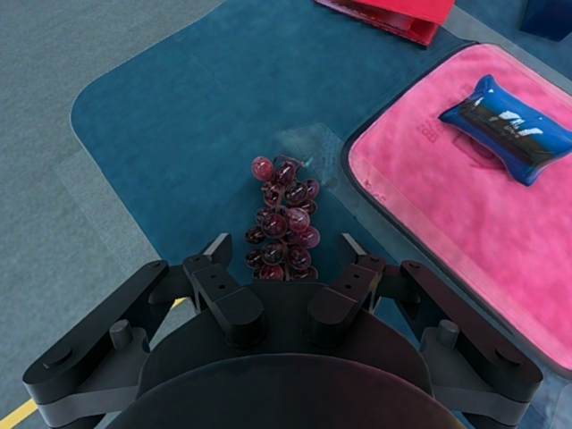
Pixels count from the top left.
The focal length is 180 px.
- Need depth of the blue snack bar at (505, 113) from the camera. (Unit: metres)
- About 0.175 m from the camera.
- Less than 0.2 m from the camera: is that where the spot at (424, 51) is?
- no
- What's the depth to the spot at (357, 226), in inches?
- 7.5 in.
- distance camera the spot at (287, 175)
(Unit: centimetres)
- About 16.3 cm.
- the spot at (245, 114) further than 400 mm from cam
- no
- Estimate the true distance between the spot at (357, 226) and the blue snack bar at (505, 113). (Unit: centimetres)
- I get 17.5 cm.
